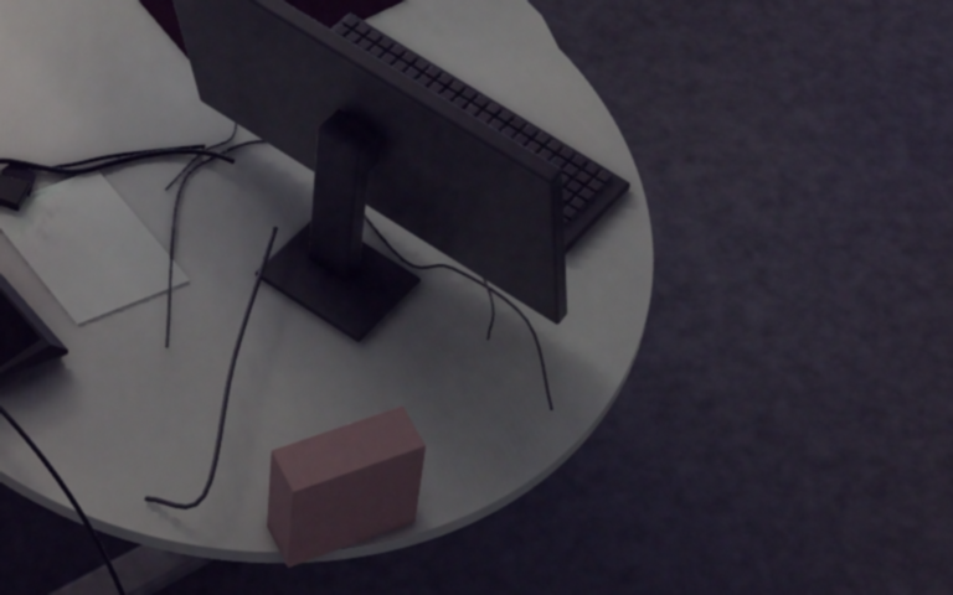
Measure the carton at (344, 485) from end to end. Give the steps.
Physical span ≈ 18.7 cm
Edge pixels: (268, 513), (424, 457)
Apparent span = √((424 − 268)² + (513 − 457)²) = 166 px
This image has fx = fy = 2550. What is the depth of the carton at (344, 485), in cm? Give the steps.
Distance from the camera = focal length × physical span ÷ apparent span = 2550 × 18.7 ÷ 166 = 287.3 cm
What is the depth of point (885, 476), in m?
3.890
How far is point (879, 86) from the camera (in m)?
4.410
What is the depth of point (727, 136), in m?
4.300
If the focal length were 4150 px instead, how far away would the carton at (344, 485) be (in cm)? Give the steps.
Distance from the camera = focal length × physical span ÷ apparent span = 4150 × 18.7 ÷ 166 = 467.5 cm
